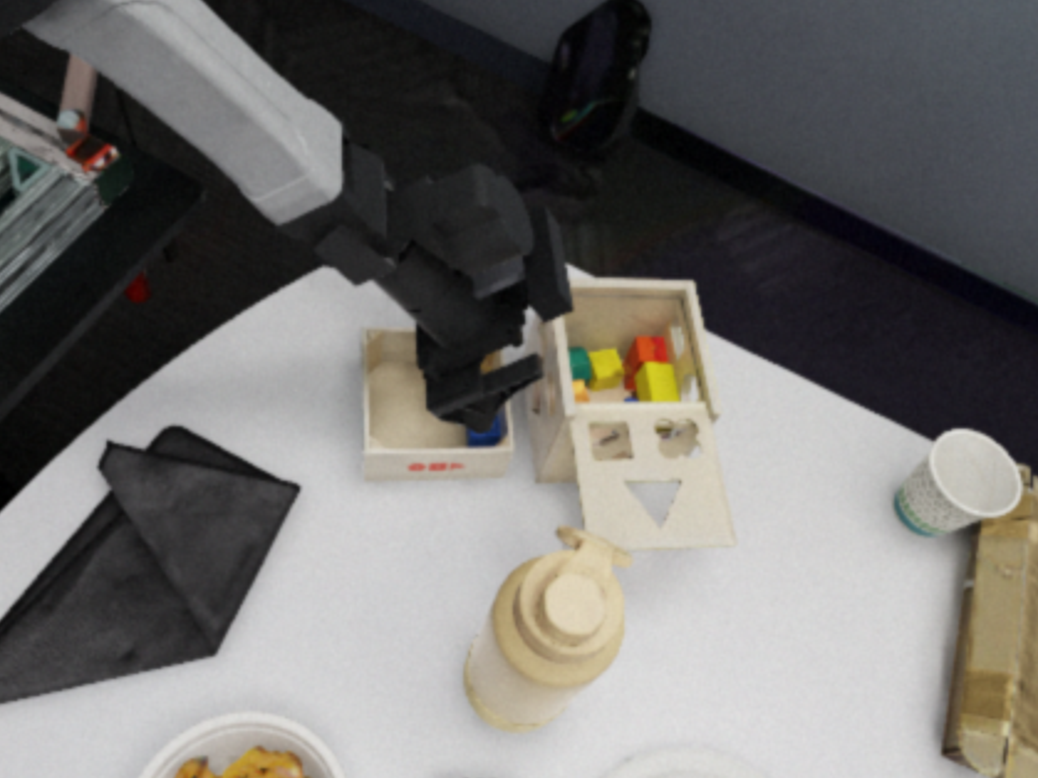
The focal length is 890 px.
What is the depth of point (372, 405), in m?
0.847
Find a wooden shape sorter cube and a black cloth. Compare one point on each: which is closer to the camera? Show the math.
Wooden shape sorter cube: pixel (657, 303), depth: about 82.6 cm
Black cloth: pixel (90, 628), depth: about 70.7 cm
Compare the depths: 70.7 < 82.6
Answer: black cloth
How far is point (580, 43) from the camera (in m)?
1.900
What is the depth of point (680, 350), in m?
0.840
